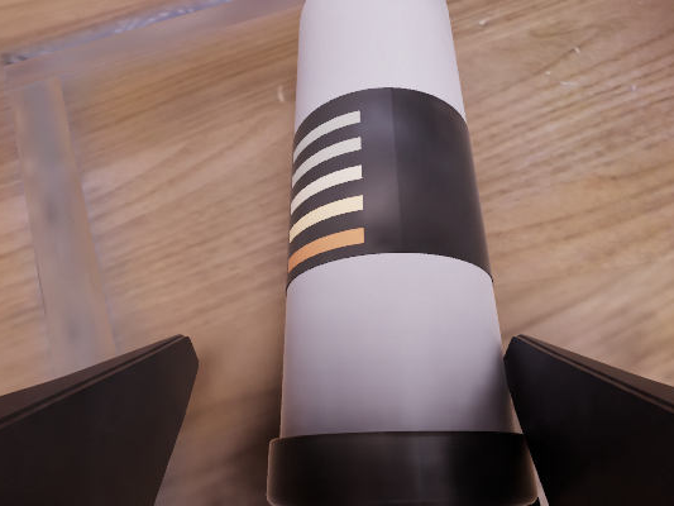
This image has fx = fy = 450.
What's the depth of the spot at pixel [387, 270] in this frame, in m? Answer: I'd say 0.102 metres.
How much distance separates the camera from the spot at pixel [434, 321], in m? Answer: Roughly 0.097 metres.
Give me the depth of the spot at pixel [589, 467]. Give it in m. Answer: It's roughly 0.071 metres from the lens.
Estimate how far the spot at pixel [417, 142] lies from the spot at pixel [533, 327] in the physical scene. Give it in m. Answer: 0.083 metres
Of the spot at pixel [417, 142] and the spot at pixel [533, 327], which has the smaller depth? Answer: I'd say the spot at pixel [417, 142].
